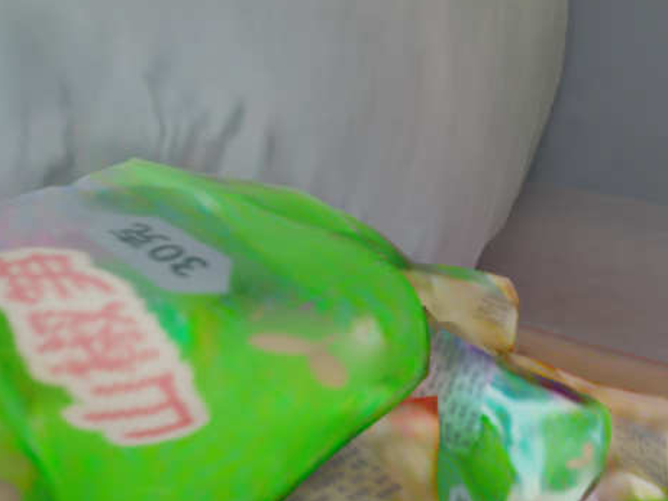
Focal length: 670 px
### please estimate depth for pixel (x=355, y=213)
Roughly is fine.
69 cm

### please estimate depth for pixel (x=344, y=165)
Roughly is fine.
63 cm

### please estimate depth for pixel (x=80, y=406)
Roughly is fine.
12 cm

